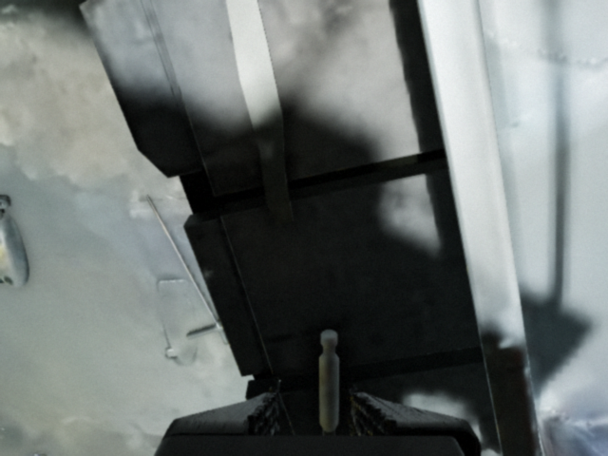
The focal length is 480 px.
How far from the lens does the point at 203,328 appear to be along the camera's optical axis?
568 mm

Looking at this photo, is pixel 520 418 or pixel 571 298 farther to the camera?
pixel 571 298

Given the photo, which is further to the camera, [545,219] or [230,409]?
[545,219]

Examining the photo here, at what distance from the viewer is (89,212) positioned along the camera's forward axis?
0.51m

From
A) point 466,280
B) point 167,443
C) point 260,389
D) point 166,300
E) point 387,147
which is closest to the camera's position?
point 167,443

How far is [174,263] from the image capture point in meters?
0.54

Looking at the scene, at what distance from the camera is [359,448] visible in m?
0.11

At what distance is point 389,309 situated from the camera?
18.6 cm

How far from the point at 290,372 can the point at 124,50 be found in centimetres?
13.6

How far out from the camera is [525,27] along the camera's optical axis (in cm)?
13.9

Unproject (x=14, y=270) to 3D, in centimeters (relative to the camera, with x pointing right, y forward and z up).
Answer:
(-31.7, 52.4, -4.6)

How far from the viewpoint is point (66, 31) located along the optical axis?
0.43 meters

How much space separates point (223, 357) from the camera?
592mm

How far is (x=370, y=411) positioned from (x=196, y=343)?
474 millimetres

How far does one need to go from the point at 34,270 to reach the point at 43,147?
0.491ft

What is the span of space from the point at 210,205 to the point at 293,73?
0.200 ft

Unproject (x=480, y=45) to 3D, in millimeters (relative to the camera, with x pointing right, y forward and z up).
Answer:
(38, 103, 40)
